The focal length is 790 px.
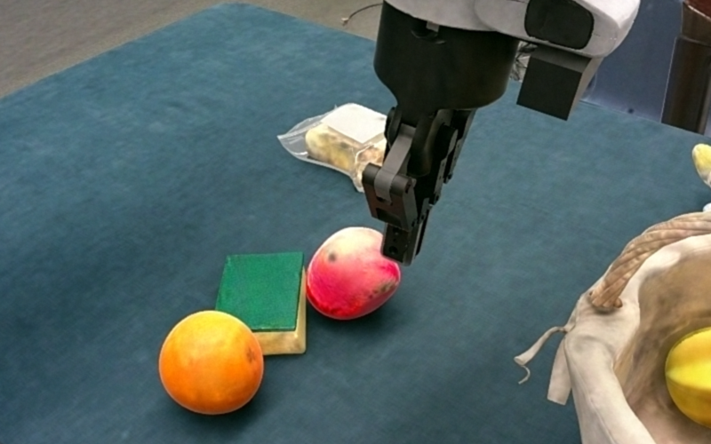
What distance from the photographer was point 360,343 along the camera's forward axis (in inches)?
25.45

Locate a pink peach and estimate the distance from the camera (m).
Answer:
(340, 284), 0.623 m

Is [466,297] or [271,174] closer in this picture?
[466,297]

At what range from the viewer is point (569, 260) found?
0.709 meters

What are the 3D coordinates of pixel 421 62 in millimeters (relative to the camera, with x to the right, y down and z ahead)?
(33, -80, 398)

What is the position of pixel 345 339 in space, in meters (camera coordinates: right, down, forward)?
(-0.008, 0.096, 0.651)

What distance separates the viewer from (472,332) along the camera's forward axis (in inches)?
25.47

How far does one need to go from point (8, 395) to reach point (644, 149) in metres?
0.655

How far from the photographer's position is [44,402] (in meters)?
0.619

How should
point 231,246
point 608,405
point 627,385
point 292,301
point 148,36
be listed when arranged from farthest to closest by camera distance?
point 148,36
point 231,246
point 292,301
point 627,385
point 608,405

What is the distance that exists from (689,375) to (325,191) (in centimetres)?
42.2

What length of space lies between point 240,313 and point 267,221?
16.4 centimetres

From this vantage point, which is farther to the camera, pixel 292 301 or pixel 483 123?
pixel 483 123

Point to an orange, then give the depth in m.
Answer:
(205, 346), 0.555 m

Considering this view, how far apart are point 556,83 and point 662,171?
495 millimetres

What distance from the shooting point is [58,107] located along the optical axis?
1.026 meters

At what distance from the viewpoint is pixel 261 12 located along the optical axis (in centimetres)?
123.3

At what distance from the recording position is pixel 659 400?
0.545 m

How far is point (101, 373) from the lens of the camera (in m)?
0.640
